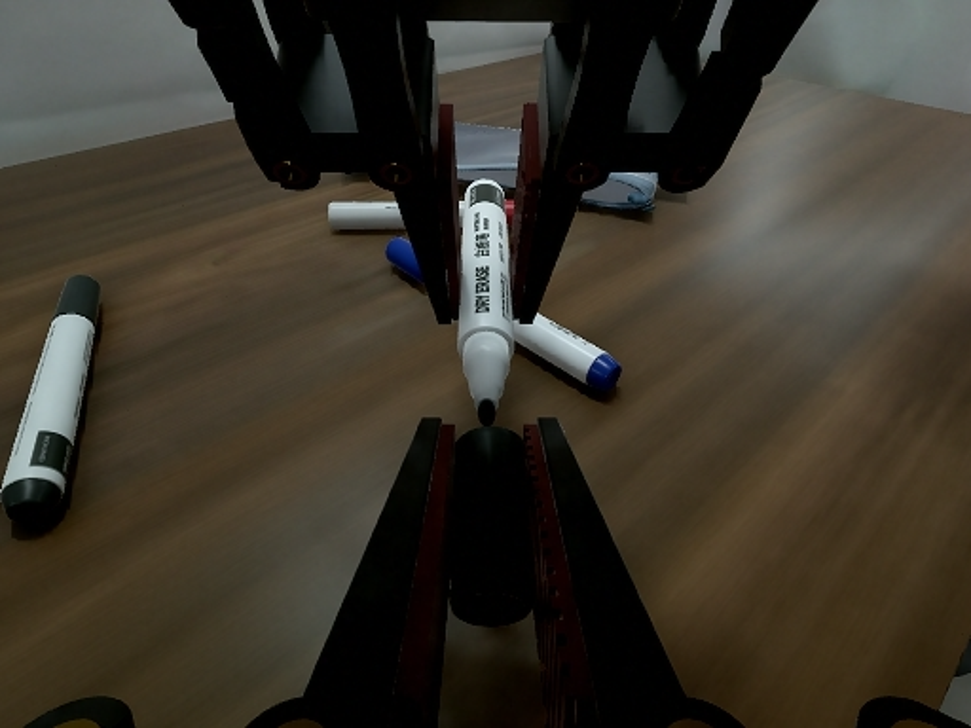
the blue-capped white marker located at x=607, y=372 less than 20 cm from the end effector fingertips
Write 1 for yes and 0 for no.
Answer: 1
how far do I still have to push forward to be even with the red-capped white marker located at x=342, y=220
[centimeters] Use a full sentence.
Answer: The approach-axis offset between the TCP and the red-capped white marker located at x=342, y=220 is 23.9 cm.
Would the white marker located at x=490, y=319 remain out ahead of the end effector after it moves 5 cm forward? Write 1 for yes and 0 for no.
Answer: 0
